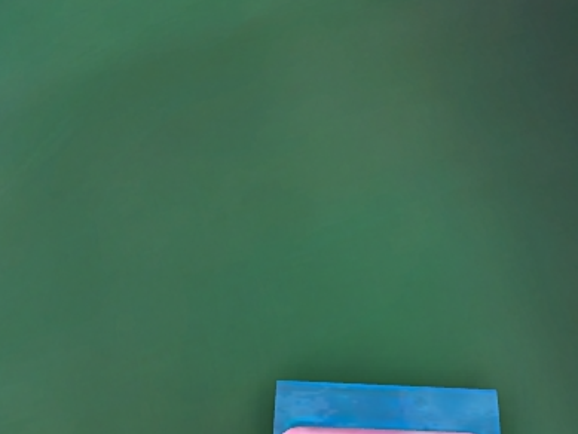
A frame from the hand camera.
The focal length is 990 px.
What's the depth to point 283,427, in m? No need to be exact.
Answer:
Maybe 0.24 meters.
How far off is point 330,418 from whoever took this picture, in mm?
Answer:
239 millimeters, roughly.
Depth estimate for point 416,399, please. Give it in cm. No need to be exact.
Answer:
About 24 centimeters.
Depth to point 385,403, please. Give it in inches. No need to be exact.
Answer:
Around 9 inches.
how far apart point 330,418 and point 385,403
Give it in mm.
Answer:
Looks like 14 millimeters.
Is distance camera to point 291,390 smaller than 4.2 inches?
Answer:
No
